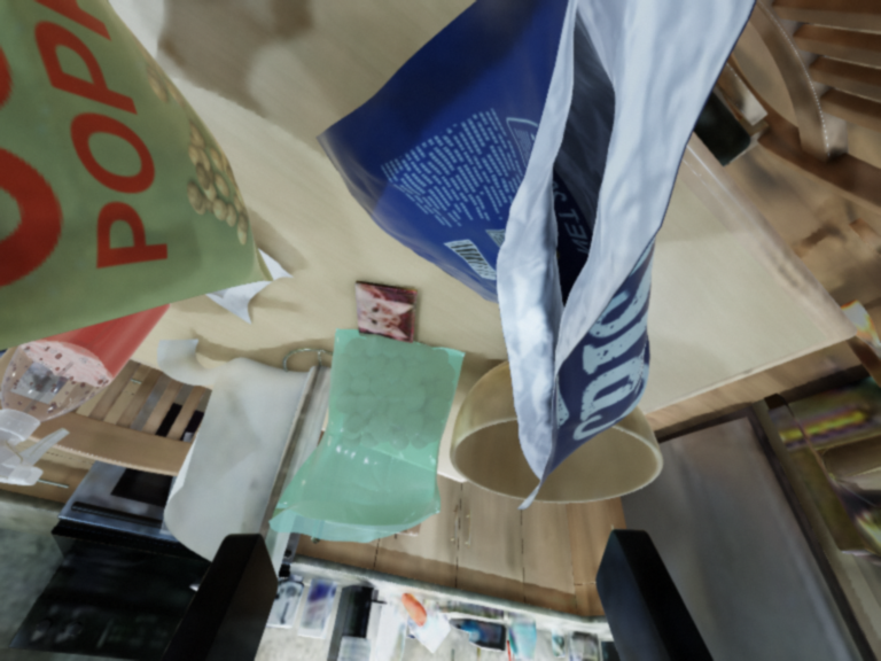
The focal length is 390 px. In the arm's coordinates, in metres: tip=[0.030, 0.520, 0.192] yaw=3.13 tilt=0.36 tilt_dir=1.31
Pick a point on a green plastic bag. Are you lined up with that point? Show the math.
Green plastic bag: pixel (369, 403)
Spot straight below the gripper: (468, 187)
Gap right in the picture ≈ -0.105 m
Gap up in the picture ≈ -0.313 m
Picture right, in the arm's axes = (cos(yaw), sin(yaw)) = (cos(3.13), sin(3.13)) = (-1.000, 0.012)
Picture up, in the arm's axes = (-sin(yaw), cos(yaw)) = (-0.012, -1.000)
Move = gap right × picture right + gap up × picture up = -0.105 × (-1.000, 0.012) + (-0.313) × (-0.012, -1.000) = (0.109, 0.312) m
Goal = tip + move = (0.030, 0.520) + (0.109, 0.312) = (0.139, 0.832) m
Length of the move = √(0.109² + 0.312²) = 0.330 m
Lined up (within 0.02 m)? 0.330 ≥ 0.02, so no
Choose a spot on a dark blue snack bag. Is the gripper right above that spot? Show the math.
Dark blue snack bag: pixel (586, 121)
Spot straight below the gripper: (468, 187)
Gap right in the picture ≈ 0.049 m
Gap up in the picture ≈ 0.037 m
Picture right, in the arm's axes = (cos(yaw), sin(yaw)) = (cos(3.13), sin(3.13)) = (-1.000, 0.012)
Picture up, in the arm's axes = (-sin(yaw), cos(yaw)) = (-0.012, -1.000)
Move = gap right × picture right + gap up × picture up = 0.049 × (-1.000, 0.012) + 0.037 × (-0.012, -1.000) = (-0.049, -0.036) m
Goal = tip + move = (0.030, 0.520) + (-0.049, -0.036) = (-0.019, 0.484) m
Length of the move = √((-0.049)² + (-0.036)²) = 0.061 m
Lined up (within 0.02 m)? 0.061 ≥ 0.02, so no
